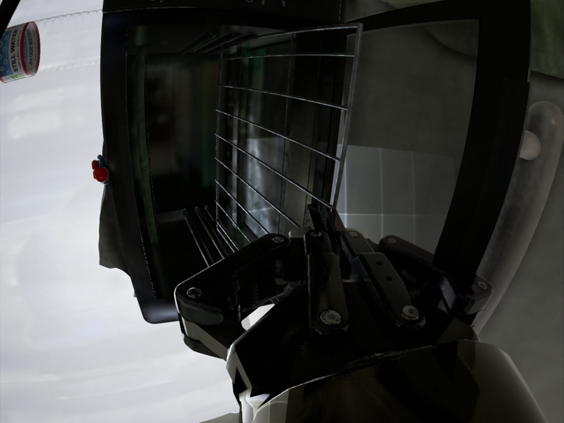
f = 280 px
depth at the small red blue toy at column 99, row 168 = 17.1 centimetres
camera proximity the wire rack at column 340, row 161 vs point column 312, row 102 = The wire rack at column 340, row 161
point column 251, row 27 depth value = 17.9 centimetres
